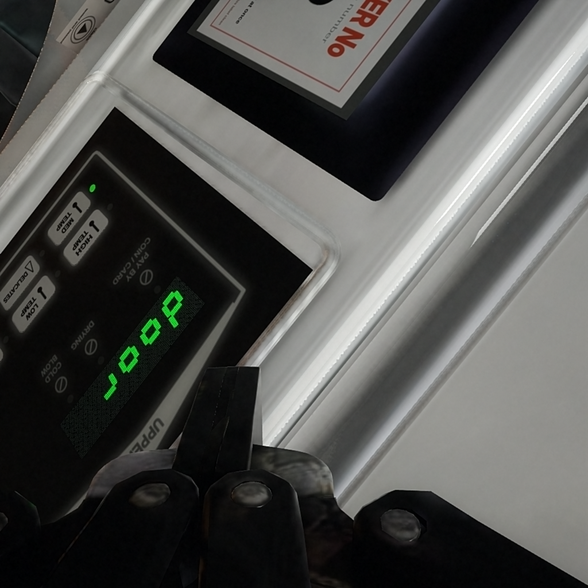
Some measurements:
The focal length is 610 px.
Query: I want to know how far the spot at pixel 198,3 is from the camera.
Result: Maybe 10.1 in.
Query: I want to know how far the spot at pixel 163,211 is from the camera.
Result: Maybe 8.9 in.
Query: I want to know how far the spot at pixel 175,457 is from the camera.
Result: Maybe 3.5 in.
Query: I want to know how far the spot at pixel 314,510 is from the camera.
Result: Maybe 3.2 in.
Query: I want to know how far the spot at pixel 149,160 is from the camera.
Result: Maybe 9.4 in.
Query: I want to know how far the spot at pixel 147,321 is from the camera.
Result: Maybe 8.3 in.
